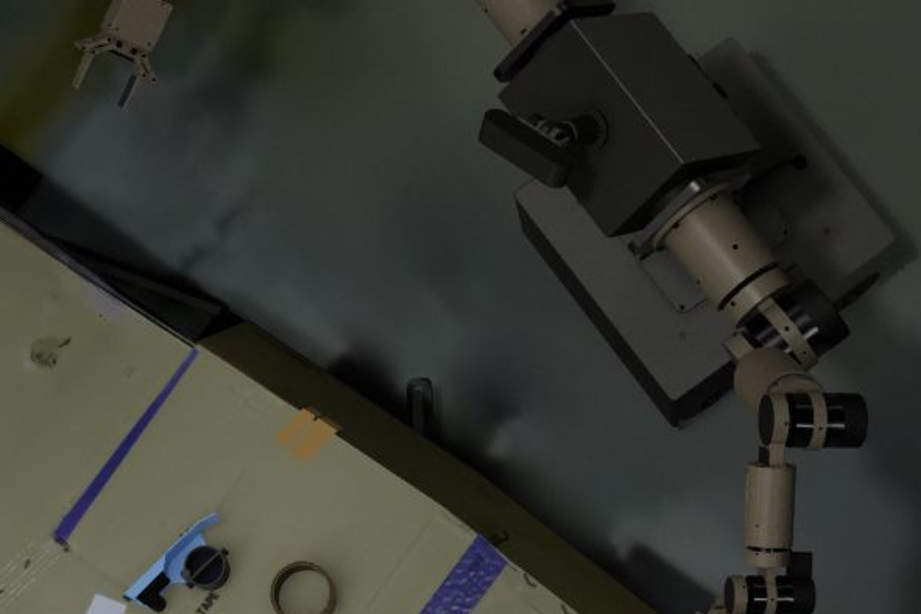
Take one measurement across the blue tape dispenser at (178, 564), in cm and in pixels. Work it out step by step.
Real span: about 8.4 cm
Edges: (166, 551), (202, 590)
Apparent span = sqrt((202 - 166)^2 + (590 - 551)^2) = 53 px
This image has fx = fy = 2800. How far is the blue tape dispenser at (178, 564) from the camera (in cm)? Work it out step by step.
Depth = focal length * real span / apparent span = 2800 * 8.4 / 53 = 443.8 cm
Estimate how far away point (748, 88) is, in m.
5.171
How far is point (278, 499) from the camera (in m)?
4.447
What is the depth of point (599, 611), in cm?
439.8
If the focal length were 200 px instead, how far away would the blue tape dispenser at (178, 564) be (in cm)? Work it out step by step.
Depth = focal length * real span / apparent span = 200 * 8.4 / 53 = 31.7 cm
